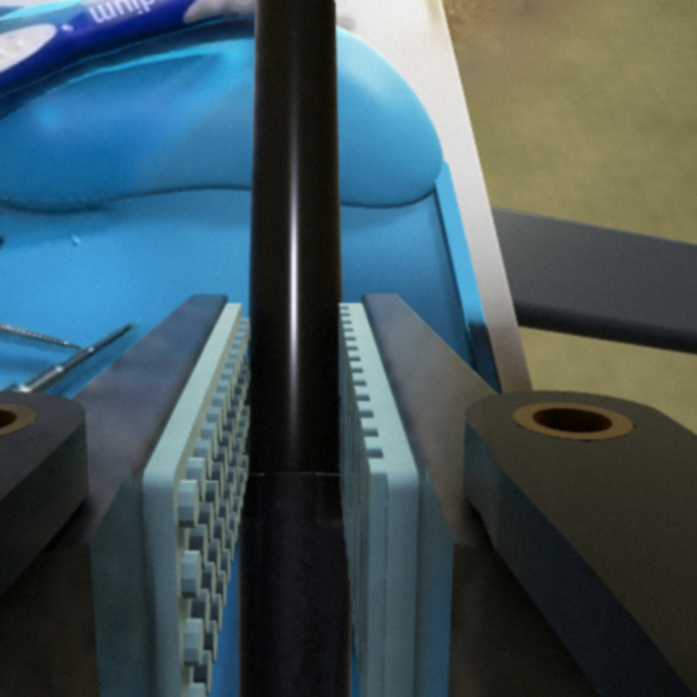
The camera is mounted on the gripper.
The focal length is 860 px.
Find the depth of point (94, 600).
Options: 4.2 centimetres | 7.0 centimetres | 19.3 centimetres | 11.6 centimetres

4.2 centimetres

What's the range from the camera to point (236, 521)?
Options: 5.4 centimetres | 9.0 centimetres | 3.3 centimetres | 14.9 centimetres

9.0 centimetres

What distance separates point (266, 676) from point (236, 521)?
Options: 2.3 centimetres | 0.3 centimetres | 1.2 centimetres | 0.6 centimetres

2.3 centimetres

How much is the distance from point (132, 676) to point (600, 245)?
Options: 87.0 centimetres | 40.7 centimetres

40.7 centimetres

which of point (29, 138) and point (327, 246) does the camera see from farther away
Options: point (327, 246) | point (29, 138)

point (29, 138)

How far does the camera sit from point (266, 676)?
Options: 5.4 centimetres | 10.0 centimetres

10.0 centimetres

